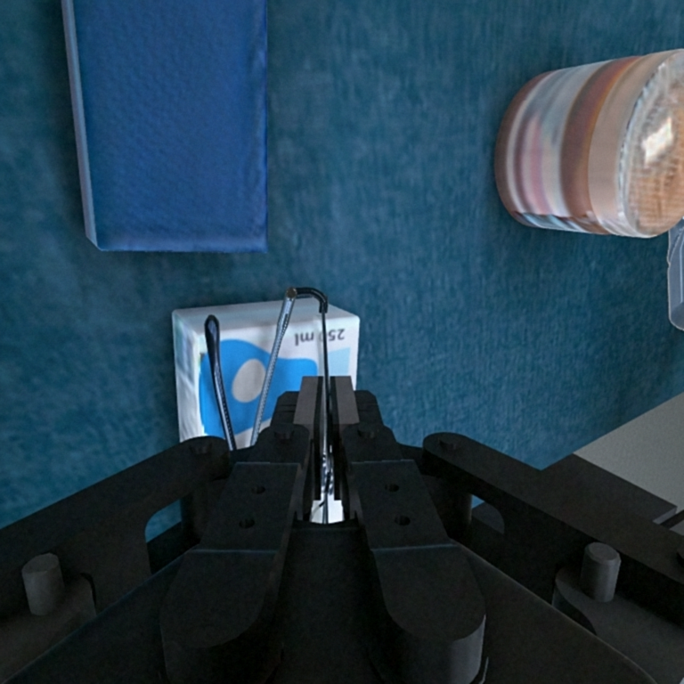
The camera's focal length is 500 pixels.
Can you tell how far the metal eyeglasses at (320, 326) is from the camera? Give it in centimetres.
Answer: Maybe 18.0 centimetres.
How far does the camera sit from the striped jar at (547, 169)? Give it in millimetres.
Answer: Estimated at 237 millimetres.
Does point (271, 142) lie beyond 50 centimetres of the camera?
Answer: no
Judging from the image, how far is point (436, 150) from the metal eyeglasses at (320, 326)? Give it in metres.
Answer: Somewhere around 0.119 metres.
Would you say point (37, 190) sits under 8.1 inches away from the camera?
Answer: yes
